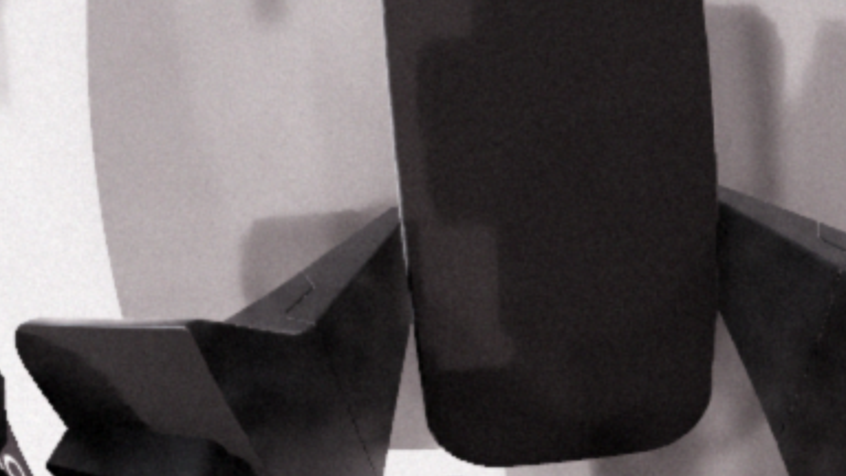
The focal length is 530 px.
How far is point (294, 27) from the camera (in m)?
0.116
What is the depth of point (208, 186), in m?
0.122
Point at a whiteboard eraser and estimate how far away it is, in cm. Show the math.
Position in the image: (543, 307)
Edge pixels: (392, 149), (715, 122)
Span in the image = √((715 - 392)² + (149 - 122)²) = 324 px
True span ≈ 5.5 cm
Distance = focal length · true span / span in the image = 530 · 5.5 / 324 = 9.0 cm
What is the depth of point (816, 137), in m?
0.115
